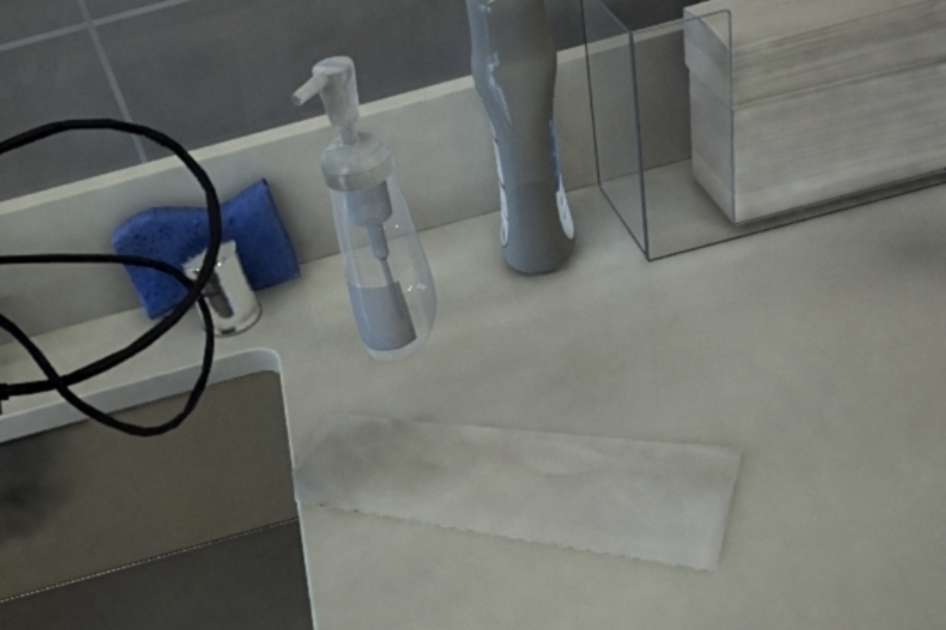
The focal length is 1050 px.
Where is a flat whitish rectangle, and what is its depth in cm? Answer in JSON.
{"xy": [399, 478], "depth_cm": 57.9}
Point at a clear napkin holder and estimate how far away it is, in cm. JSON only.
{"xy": [670, 195], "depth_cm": 66.7}
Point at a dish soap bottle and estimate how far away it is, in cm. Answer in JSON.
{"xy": [520, 23], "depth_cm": 60.9}
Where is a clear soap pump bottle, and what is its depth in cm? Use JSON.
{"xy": [382, 241], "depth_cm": 62.5}
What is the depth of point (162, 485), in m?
0.766
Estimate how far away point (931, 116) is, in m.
0.673
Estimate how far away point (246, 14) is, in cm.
68.1
